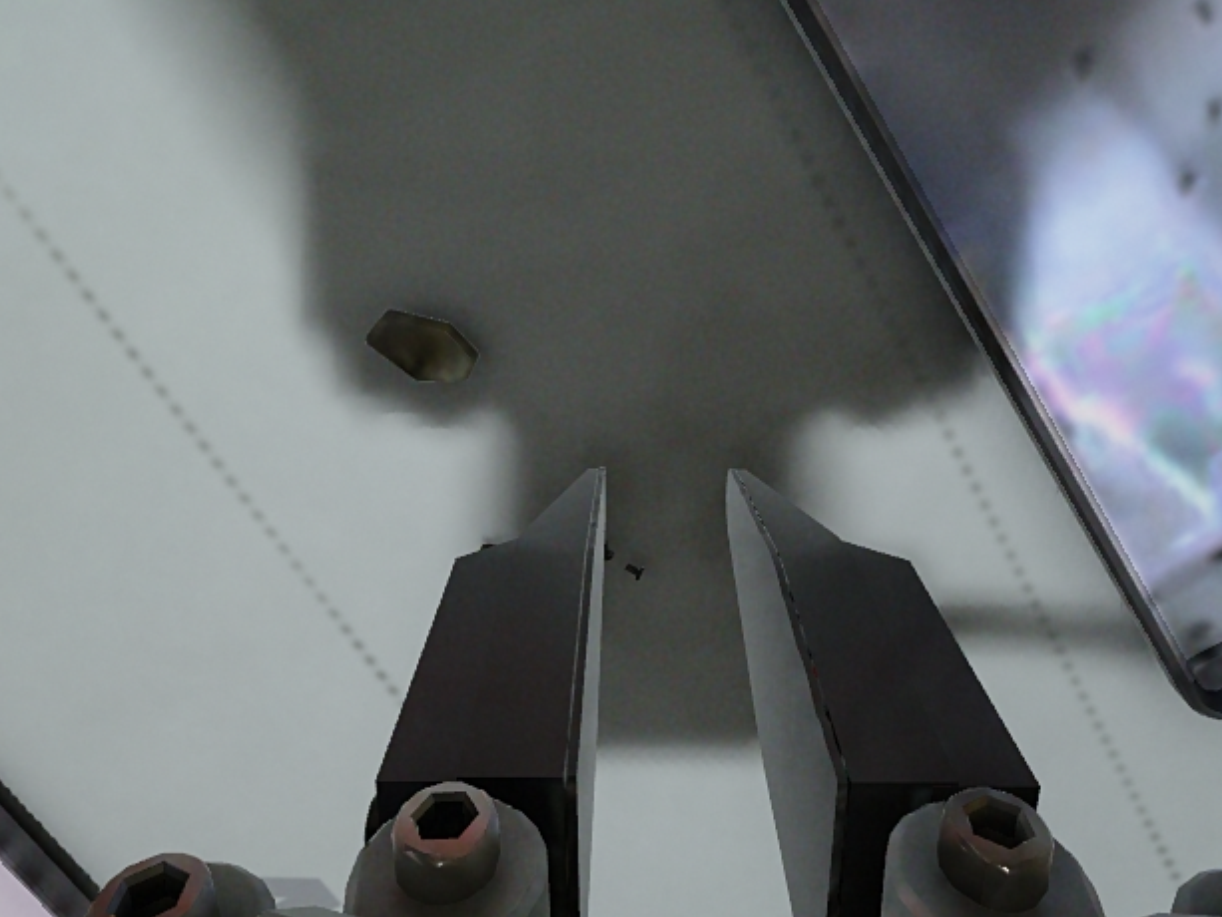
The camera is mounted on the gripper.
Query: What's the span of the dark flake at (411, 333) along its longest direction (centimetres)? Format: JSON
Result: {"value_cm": 1.5}
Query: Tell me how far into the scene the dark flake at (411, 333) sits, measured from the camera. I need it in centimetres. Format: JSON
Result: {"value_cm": 12.5}
